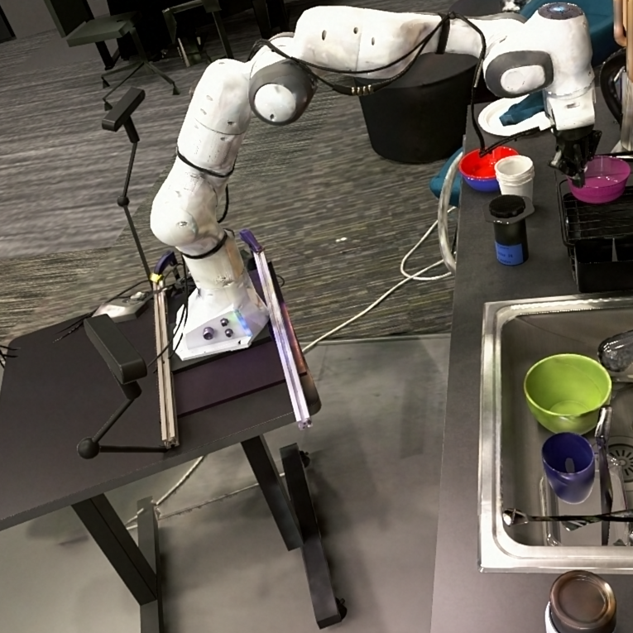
Check which of point (107,424) and the green bowl at (562,405) is farther from the camera. green bowl at (562,405)
Point (549,392) or point (503,447): which one is farther away from the camera? point (549,392)
Work out how far point (501,614) is from the camera's viewpoint. Measure in m. Just the number. 0.95
Camera distance of point (214,435), in m? Just the number. 1.45
Along the camera's optical axis, how much farther is point (139,554) than point (622,218), in m? Just the number. 0.59
